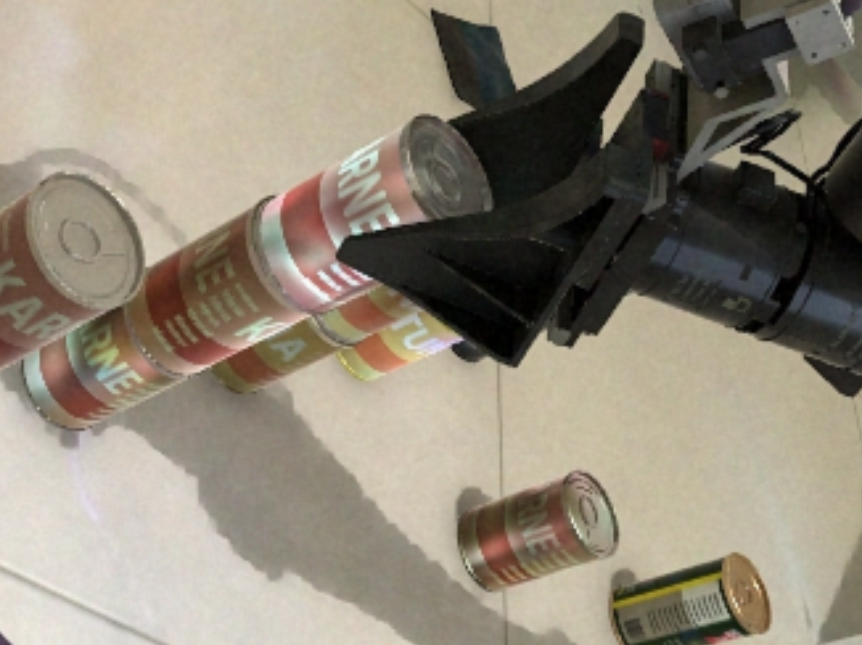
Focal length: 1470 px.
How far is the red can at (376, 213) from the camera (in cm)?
59.0
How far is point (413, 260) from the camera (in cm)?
55.8
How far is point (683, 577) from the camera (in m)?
0.960
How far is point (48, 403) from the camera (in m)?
0.691
